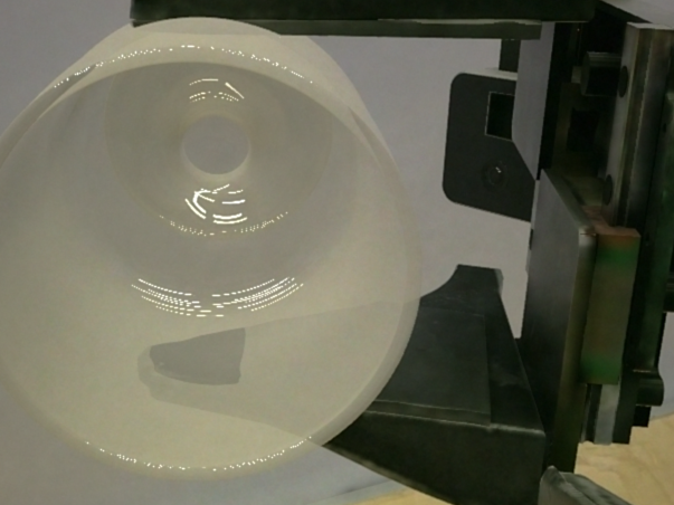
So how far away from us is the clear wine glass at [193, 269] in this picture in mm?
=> 227 mm
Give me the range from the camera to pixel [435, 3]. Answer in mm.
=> 177 mm
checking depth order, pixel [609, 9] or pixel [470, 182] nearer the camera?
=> Pixel [609, 9]
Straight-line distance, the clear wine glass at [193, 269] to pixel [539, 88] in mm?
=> 88 mm
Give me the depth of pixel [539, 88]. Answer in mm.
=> 241 mm
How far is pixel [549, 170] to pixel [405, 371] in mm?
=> 57 mm
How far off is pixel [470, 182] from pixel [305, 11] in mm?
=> 155 mm
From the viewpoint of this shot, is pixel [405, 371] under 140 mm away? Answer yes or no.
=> No
